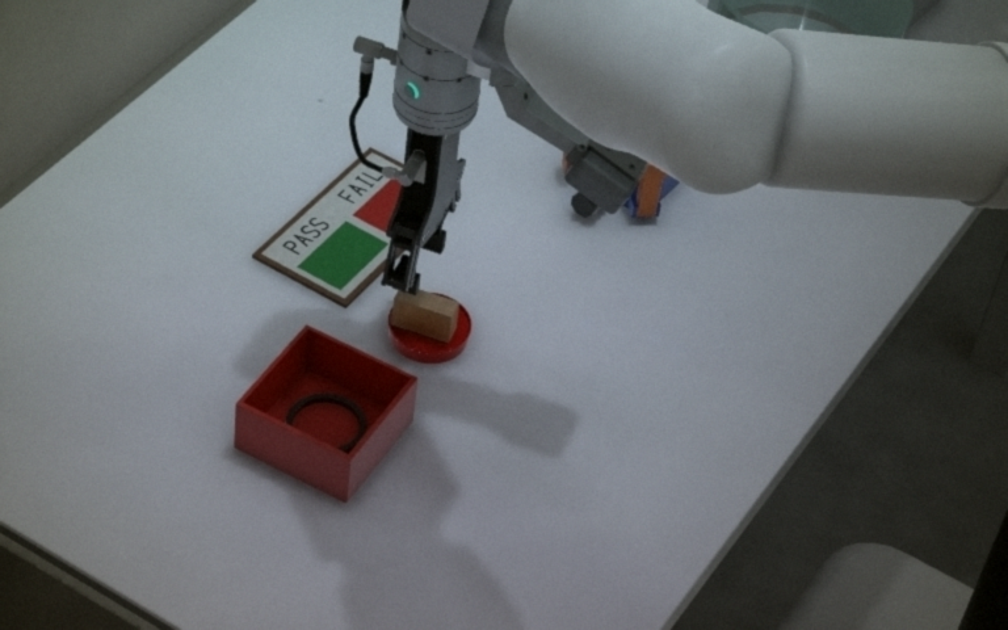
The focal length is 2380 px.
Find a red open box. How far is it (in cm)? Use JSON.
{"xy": [373, 379], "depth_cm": 167.2}
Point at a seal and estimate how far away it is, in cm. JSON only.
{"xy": [289, 418], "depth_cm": 166.1}
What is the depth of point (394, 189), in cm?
184.6
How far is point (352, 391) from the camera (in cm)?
169.2
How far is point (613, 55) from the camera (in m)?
1.25
